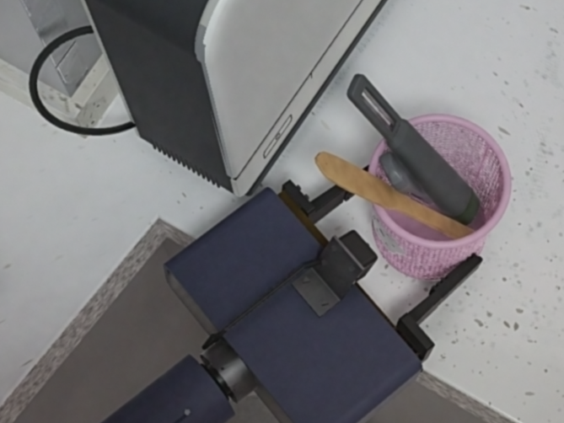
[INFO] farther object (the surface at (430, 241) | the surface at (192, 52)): The surface at (430, 241)
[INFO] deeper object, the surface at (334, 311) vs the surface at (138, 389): The surface at (138, 389)
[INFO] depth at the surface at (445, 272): 0.809 meters
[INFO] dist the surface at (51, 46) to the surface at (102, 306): 0.218 meters
